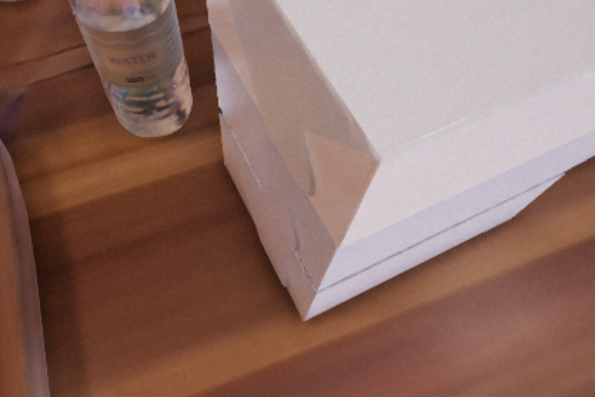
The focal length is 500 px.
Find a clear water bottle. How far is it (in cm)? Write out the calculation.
Position in the image: (133, 12)
Endpoints: (87, 44), (178, 25)
Size in pixels = sqrt((178 - 87)**2 + (44 - 25)**2) = 93 px
Real size ~ 5.3 cm
Distance from the camera = focal length * real size / size in pixels = 500 * 5.3 / 93 = 28.5 cm
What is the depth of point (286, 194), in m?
0.223
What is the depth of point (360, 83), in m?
0.134
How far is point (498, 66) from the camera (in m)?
0.137
